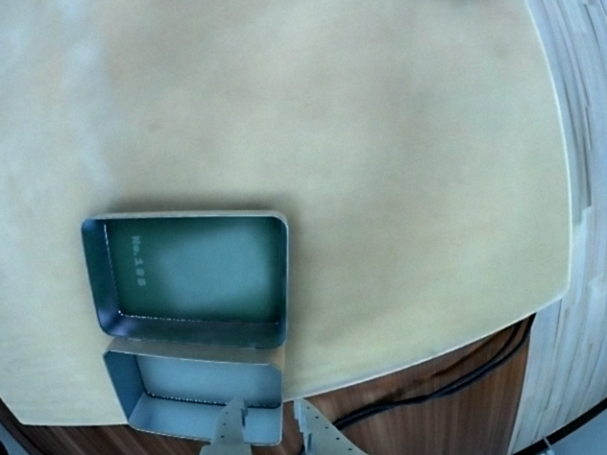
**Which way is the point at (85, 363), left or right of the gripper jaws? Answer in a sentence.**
Measured against the claw, the point at (85, 363) lies left.

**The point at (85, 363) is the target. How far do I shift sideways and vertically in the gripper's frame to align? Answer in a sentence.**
The sideways and vertical offset from the gripper's axis to the point at (85, 363) is 15.0 centimetres left and 1.6 centimetres down.

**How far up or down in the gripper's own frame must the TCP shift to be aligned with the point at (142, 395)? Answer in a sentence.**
The up/down move of the end effector in its own frame that lines it up with the point at (142, 395) is 3.5 centimetres down.

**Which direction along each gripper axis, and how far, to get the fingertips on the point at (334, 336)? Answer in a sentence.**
Relative to the jaws and in their own frame, the point at (334, 336) is 4.4 centimetres right, 2.5 centimetres up and 3.5 centimetres forward.

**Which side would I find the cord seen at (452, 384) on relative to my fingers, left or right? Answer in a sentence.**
From the hand's current position, the cord seen at (452, 384) is to the right.

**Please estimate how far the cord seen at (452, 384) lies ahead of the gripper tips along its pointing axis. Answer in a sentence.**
The approach-axis offset between the TCP and the cord seen at (452, 384) is 3.9 centimetres.

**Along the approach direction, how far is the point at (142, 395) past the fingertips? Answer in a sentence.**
The axial distance from the jaws to the point at (142, 395) is 4.6 centimetres.

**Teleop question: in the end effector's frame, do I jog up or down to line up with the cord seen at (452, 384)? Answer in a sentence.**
To aim directly at the cord seen at (452, 384), the end effector must shift, in its own frame, down.

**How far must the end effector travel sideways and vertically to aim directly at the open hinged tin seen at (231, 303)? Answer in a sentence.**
To aim the arm at the open hinged tin seen at (231, 303), jog it 2.0 centimetres left and 4.9 centimetres up.

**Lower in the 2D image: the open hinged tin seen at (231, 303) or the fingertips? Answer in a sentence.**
In the 2D image, the fingertips appear lower than the open hinged tin seen at (231, 303).

